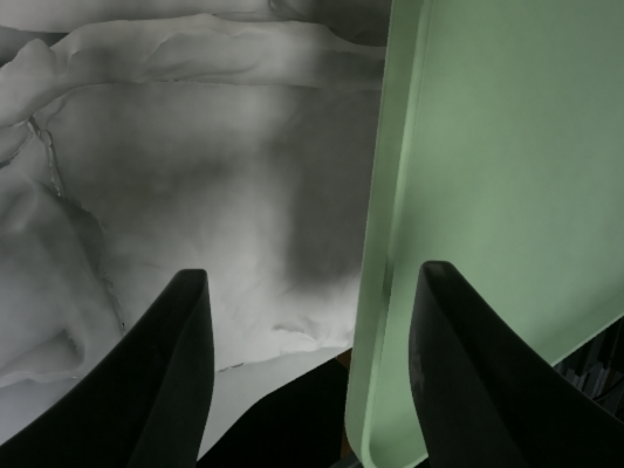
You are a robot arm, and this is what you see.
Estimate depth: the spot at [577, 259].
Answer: ~0.290 m.
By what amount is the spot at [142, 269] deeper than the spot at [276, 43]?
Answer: ~0.051 m.
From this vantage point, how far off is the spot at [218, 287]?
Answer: ~0.295 m.
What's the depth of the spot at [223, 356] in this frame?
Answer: ~0.330 m.
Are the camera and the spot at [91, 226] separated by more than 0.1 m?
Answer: Yes.
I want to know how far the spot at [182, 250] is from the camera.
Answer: ~0.271 m.
